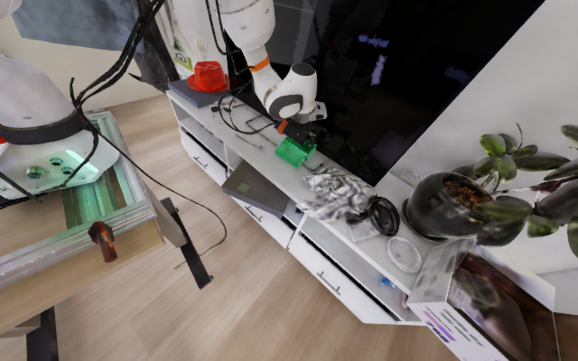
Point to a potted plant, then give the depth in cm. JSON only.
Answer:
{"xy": [454, 210], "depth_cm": 51.7}

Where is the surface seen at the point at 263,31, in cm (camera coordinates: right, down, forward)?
(-5.0, -28.8, 33.1)

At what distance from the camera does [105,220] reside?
1.296 ft

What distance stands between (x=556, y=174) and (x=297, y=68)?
0.67 meters

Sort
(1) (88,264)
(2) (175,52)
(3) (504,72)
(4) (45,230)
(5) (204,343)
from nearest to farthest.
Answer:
(1) (88,264) → (4) (45,230) → (3) (504,72) → (5) (204,343) → (2) (175,52)

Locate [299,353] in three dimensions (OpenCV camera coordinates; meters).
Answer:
(0.051, 0.844, 0.840)

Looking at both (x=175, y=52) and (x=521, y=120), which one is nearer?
(x=521, y=120)

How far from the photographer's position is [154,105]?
1.85m

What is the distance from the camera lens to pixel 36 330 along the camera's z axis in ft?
2.25

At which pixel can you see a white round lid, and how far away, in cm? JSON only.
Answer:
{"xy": [401, 251], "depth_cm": 61.3}

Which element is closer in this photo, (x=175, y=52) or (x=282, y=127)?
(x=282, y=127)

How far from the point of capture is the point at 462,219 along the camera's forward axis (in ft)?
1.67

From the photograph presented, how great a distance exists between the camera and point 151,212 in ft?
1.42

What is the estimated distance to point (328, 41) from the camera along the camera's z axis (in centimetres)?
55.5

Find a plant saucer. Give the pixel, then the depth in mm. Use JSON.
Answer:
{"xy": [433, 237], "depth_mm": 666}

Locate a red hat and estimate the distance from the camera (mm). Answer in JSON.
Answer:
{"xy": [209, 78], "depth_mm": 977}

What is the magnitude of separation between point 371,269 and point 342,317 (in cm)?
43.4

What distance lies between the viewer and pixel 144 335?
79.2cm

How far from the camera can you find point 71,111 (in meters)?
0.39

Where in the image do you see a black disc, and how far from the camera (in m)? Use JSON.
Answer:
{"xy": [382, 213], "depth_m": 0.662}

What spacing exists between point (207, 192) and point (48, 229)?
0.90 metres

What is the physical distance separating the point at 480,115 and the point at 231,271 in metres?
1.35
